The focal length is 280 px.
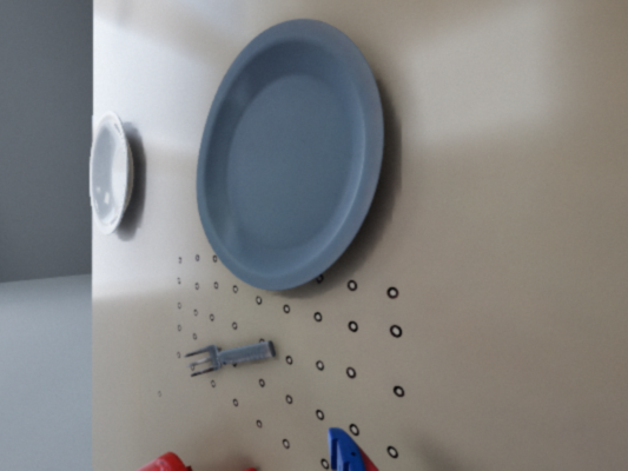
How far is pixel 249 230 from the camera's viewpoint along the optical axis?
8.37 inches

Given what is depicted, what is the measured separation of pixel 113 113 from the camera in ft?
1.134

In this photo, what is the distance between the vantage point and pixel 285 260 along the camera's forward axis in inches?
7.22

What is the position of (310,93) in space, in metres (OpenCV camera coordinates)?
(-0.002, -0.088, 0.174)

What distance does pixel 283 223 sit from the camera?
0.624 feet

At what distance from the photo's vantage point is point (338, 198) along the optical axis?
163 mm

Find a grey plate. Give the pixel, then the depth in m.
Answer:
(258, 193), 0.205 m

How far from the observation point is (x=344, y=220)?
14.7cm

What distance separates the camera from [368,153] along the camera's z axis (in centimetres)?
13.7

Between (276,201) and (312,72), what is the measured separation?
0.083m

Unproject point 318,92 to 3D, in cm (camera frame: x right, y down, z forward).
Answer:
(0.3, -8.7, 17.0)

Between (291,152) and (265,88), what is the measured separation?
0.183 feet

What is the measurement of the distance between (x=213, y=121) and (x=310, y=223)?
0.404ft

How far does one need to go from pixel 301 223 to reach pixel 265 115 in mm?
84

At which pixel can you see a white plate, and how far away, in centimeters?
(119, 177), 39.0 centimeters

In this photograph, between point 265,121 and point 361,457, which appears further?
point 265,121

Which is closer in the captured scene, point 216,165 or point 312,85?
point 312,85

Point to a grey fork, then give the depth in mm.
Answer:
[266,350], 199 mm

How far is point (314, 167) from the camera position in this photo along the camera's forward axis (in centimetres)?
17.3

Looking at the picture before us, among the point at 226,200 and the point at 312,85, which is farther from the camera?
the point at 226,200
